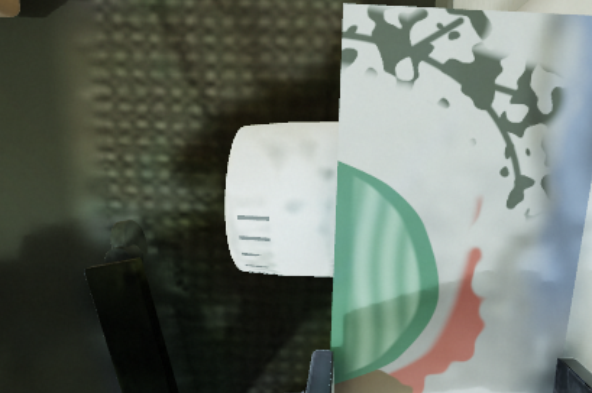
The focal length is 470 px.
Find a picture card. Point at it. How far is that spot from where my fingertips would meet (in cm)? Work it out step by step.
Where the fingertips would meet: pixel (437, 369), depth ~ 16.8 cm
Picture card: pixel (462, 383), depth ~ 15.7 cm
Forward = object depth - fingertip depth = 15.7 - 16.8 = -1.1 cm
Right of the fingertips ~ 0.6 cm
Down from the fingertips ~ 0.2 cm
Distance = sqrt(forward**2 + right**2 + down**2) = sqrt((-1.1)**2 + 0.6**2 + 0.2**2) = 1.3 cm
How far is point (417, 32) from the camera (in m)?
0.131
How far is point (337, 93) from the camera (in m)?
0.722
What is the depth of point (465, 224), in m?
0.144
